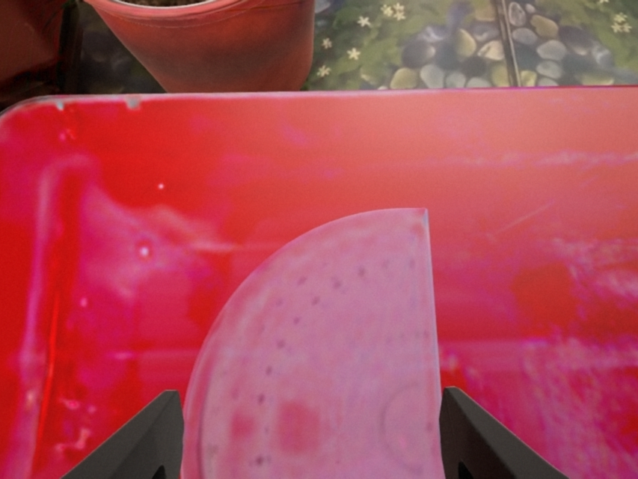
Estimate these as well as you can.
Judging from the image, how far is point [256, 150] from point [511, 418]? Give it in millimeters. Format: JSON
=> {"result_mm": 144}
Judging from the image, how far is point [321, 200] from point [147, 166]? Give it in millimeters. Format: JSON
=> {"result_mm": 74}
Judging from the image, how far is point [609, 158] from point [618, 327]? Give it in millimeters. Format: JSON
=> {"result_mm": 73}
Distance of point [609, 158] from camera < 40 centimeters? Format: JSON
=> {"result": true}
